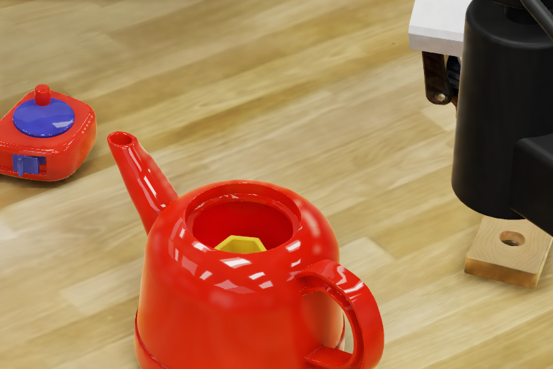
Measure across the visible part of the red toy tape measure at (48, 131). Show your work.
Physical size ≈ 5.5 cm
Edge pixels: (48, 86), (48, 181)
Apparent size = 181 − 86 = 95 px
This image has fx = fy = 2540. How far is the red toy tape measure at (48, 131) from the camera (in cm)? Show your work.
Depth = focal length × physical size / apparent size = 2540 × 5.5 / 95 = 147.1 cm
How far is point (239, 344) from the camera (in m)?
1.266
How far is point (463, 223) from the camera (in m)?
1.433
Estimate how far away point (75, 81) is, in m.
1.529
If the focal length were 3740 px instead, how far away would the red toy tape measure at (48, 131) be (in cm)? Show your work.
Depth = focal length × physical size / apparent size = 3740 × 5.5 / 95 = 216.5 cm
